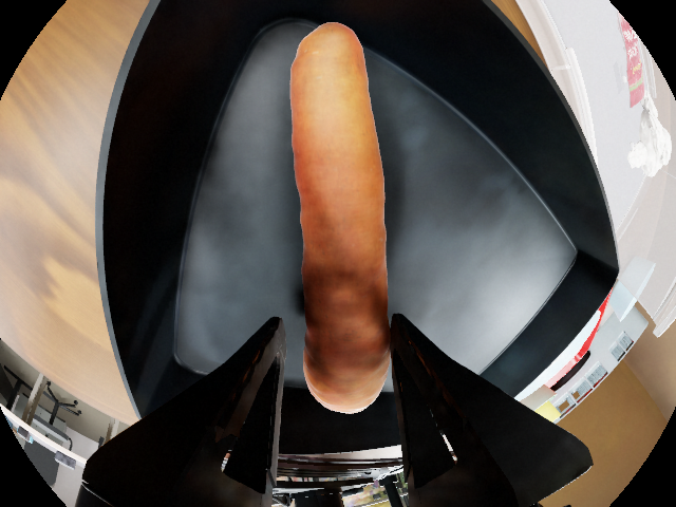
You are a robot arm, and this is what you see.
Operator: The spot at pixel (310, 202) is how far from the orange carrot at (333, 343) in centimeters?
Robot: 4.6 centimeters
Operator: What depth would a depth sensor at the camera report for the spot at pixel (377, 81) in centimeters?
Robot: 6.7 centimeters
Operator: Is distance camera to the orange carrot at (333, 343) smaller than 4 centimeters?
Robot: No
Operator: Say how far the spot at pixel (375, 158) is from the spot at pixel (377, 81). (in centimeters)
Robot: 3.1 centimeters
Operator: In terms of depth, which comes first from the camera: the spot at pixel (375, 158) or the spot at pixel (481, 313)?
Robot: The spot at pixel (375, 158)
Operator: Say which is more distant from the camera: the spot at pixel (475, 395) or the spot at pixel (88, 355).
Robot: The spot at pixel (88, 355)
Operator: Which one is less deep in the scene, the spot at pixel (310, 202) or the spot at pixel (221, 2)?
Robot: The spot at pixel (221, 2)
